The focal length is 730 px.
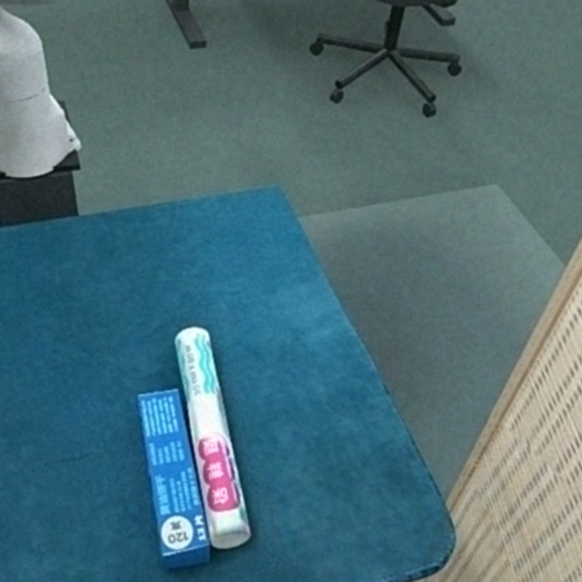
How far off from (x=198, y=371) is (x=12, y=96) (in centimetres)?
55.7

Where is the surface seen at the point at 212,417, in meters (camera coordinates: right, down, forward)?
(-0.098, 0.158, 0.910)

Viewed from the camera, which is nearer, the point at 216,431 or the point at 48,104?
the point at 216,431

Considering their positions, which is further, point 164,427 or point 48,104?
point 48,104

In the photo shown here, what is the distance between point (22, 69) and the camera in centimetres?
112.5

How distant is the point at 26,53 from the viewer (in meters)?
1.12

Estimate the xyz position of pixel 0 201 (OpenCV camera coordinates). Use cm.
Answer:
(-50.6, -15.6, 126.5)

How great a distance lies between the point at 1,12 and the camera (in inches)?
44.25

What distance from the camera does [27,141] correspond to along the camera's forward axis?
1.21 metres

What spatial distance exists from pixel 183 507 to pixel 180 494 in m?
0.02

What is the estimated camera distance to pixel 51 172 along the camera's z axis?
1269 mm

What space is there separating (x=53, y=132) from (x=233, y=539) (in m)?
0.77

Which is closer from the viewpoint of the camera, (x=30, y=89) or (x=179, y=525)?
(x=179, y=525)

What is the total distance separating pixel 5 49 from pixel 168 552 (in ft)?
2.54

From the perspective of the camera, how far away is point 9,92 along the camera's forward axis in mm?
1142

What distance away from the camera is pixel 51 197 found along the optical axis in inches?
50.96

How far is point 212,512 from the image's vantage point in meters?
0.83
